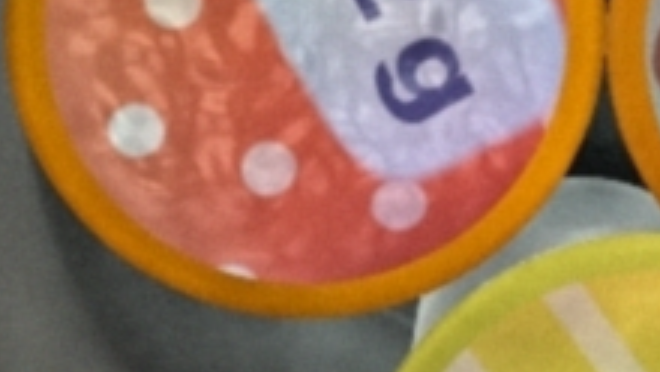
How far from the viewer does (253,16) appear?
155mm

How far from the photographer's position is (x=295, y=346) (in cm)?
21.2

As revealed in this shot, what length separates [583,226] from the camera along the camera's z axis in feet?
0.566

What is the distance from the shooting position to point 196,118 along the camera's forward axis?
0.517 ft

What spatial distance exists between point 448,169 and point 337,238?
12mm

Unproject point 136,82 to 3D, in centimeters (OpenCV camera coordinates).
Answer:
(-1.6, -0.9, 15.7)

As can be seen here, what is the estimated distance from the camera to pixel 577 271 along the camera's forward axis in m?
0.155

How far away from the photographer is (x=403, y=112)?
158 millimetres

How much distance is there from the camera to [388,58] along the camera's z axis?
156 mm

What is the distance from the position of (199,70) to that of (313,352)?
64 mm

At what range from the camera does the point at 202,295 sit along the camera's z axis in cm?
16.3

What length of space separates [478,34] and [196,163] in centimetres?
2.7

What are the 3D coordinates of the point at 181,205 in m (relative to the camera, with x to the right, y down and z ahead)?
(-0.013, 0.002, 0.160)

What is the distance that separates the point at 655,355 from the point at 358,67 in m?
0.036
